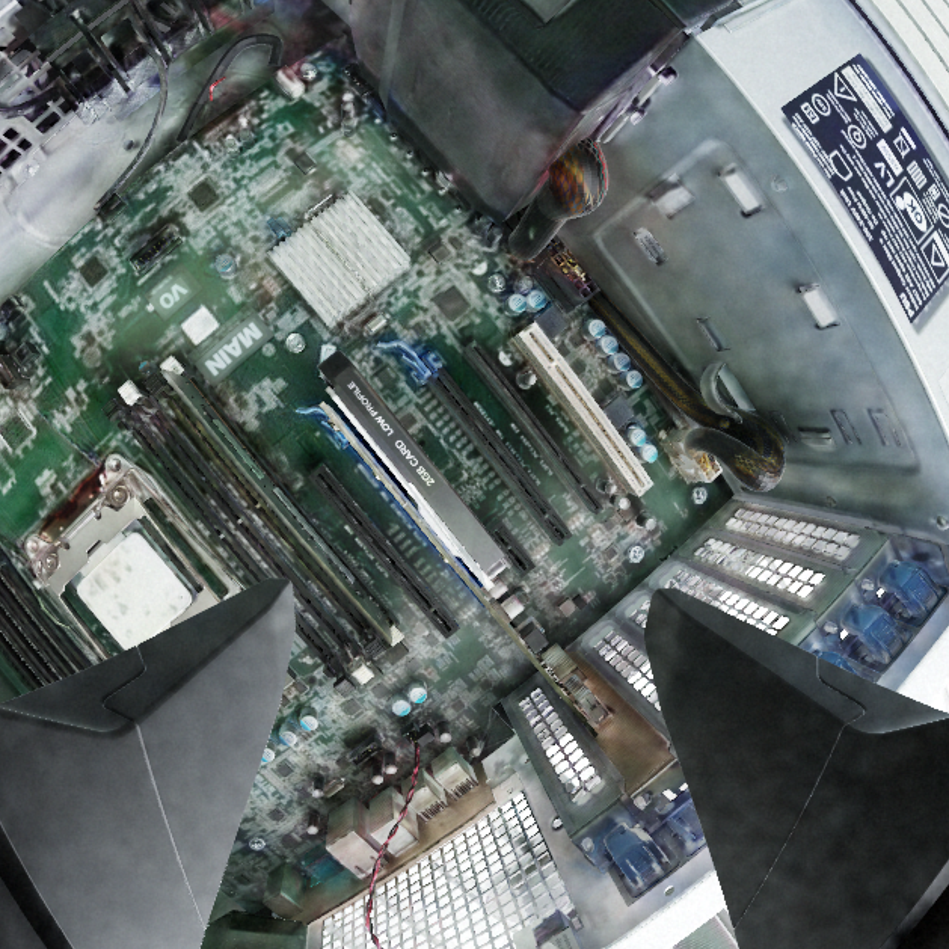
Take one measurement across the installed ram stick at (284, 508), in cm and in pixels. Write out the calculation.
Actual size ≈ 13.4 cm
Endpoints: (168, 369), (392, 637)
Size in pixels = √((392 - 168)² + (637 - 369)²) = 349 px
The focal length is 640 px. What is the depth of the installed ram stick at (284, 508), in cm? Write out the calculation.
Distance from the camera = focal length × actual size / size in pixels = 640 × 13.4 / 349 = 24.6 cm
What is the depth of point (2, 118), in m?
0.19
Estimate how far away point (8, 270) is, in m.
0.25
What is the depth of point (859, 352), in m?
0.14
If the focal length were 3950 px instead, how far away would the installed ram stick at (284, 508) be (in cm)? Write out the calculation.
Distance from the camera = focal length × actual size / size in pixels = 3950 × 13.4 / 349 = 151.7 cm
